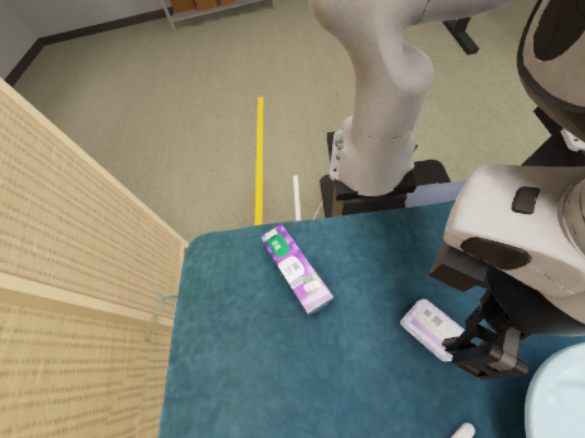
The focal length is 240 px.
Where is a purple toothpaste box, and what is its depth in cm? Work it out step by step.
Position in the image: (292, 263)
Edges: (271, 230), (322, 308)
Apparent size = sqrt((322 - 271)^2 + (308 - 230)^2) = 93 px
True size ≈ 18.3 cm
Depth = focal length * true size / apparent size = 240 * 18.3 / 93 = 47.2 cm
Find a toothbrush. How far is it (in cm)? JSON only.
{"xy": [459, 437], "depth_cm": 33.6}
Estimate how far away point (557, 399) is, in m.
0.34
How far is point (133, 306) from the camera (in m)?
0.93
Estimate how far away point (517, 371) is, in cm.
17.8
